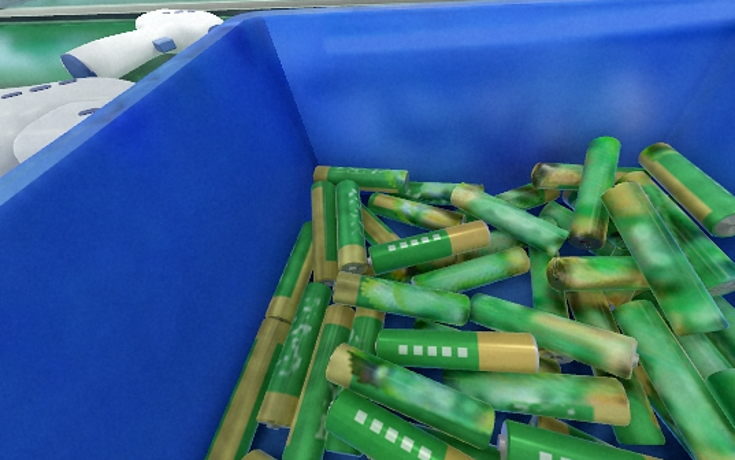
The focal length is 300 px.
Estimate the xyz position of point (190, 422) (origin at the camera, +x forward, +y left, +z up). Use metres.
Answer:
(0.076, 0.042, -0.047)

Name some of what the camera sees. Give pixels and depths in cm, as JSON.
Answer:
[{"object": "green battery", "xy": [355, 259], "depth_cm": 10.1}]

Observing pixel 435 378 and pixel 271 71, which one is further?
pixel 271 71

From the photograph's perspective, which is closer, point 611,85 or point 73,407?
point 73,407

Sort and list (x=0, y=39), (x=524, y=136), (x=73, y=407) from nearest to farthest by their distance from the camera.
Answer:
1. (x=73, y=407)
2. (x=524, y=136)
3. (x=0, y=39)

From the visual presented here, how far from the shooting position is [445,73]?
0.106 metres

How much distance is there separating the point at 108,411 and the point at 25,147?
0.560 feet

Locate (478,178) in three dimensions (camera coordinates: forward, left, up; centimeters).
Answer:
(13.4, -5.2, 2.4)

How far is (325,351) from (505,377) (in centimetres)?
5.2

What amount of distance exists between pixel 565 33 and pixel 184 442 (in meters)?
0.157

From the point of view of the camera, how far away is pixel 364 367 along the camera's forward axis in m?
0.078

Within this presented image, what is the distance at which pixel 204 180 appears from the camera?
3.28 inches

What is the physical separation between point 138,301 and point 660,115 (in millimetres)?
168

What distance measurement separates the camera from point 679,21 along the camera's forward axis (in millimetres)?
83

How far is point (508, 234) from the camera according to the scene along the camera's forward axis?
0.367ft

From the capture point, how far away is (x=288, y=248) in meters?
0.121

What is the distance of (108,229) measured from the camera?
6.1cm

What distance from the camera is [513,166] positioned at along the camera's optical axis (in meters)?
0.126
